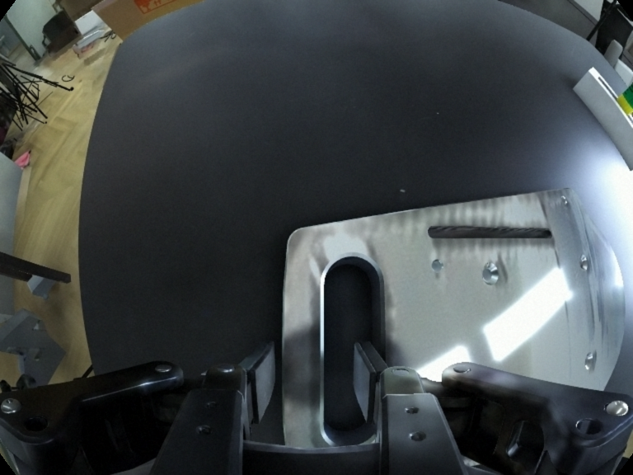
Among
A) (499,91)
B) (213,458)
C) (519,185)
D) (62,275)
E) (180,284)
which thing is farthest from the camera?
(62,275)

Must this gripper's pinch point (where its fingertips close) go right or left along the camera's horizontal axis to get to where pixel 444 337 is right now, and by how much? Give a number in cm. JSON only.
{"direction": "right", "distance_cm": 6.1}

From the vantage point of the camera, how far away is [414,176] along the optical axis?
153 mm

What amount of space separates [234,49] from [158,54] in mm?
96

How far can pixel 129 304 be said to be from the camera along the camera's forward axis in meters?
0.13

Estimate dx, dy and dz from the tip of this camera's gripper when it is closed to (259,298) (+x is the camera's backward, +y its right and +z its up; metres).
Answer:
(-0.019, -0.029, 0.026)

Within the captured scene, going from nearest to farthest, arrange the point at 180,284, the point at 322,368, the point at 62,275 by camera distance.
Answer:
the point at 322,368 < the point at 180,284 < the point at 62,275

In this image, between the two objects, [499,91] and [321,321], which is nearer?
[321,321]

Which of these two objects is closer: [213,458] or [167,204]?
[213,458]

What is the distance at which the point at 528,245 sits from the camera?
4.75 inches

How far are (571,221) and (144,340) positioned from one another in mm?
291

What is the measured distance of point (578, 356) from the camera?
9.9 cm

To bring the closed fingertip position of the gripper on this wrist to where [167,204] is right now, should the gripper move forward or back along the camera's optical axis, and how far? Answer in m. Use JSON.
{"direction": "forward", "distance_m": 0.034}

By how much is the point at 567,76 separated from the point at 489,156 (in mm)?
339

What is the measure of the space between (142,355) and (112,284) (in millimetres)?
49

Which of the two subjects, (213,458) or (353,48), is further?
(353,48)

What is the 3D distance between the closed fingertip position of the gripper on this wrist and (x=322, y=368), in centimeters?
0.8

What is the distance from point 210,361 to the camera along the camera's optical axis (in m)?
0.12

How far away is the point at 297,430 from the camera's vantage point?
0.10 m

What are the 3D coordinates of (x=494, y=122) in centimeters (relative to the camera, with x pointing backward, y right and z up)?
(-17.2, 15.0, 9.7)

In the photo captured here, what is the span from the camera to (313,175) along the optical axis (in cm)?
15.2

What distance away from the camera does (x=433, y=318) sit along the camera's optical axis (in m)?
0.11

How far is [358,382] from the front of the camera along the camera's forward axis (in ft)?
0.31

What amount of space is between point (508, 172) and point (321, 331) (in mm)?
175

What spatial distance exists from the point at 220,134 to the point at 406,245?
13.7 centimetres

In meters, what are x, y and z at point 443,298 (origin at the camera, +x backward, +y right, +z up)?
(-0.112, 0.060, -0.029)

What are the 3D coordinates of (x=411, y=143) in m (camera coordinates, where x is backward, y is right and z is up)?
(-0.161, 0.064, 0.063)
